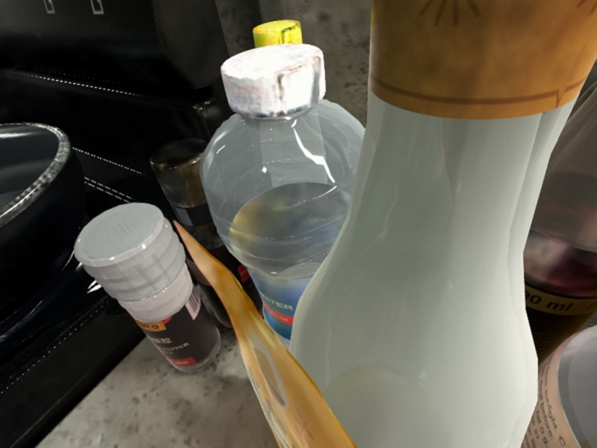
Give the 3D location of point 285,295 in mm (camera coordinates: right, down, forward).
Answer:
(-7, 39, 174)

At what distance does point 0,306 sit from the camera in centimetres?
23.1

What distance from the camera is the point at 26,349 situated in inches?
8.40

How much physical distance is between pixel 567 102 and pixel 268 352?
96 millimetres

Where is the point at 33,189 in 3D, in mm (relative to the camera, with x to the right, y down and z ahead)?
(-195, -25, 230)

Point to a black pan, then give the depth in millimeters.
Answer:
(41,246), 238 millimeters

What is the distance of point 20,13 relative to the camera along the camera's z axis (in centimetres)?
30.2

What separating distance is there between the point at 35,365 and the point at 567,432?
11.08 inches

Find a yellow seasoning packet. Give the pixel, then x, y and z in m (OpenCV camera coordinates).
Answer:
(277, 386), at (-0.007, 0.056, 0.107)

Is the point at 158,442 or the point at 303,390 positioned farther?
the point at 158,442

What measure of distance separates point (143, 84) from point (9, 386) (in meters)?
0.27

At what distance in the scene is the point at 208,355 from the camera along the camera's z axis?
0.801 ft

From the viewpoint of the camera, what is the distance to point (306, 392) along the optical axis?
0.277 ft

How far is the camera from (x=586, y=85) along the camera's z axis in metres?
0.21

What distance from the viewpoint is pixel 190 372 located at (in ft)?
0.82

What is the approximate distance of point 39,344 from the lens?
0.22m

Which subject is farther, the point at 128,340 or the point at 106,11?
the point at 128,340

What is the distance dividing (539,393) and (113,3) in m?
0.33

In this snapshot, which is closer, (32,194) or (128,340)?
(32,194)
